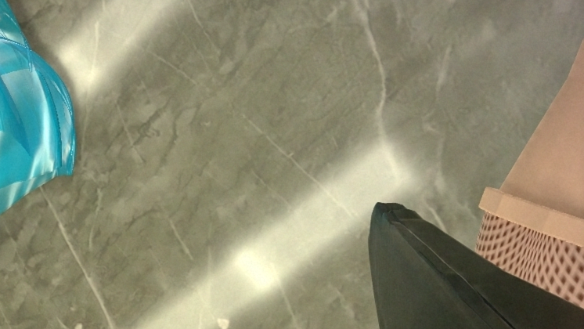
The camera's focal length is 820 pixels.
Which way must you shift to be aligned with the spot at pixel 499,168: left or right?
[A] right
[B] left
[A] right
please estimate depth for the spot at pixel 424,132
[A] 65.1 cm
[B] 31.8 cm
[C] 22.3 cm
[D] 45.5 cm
[D] 45.5 cm
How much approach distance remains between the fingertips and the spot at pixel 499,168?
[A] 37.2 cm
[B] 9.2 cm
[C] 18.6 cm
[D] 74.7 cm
[C] 18.6 cm
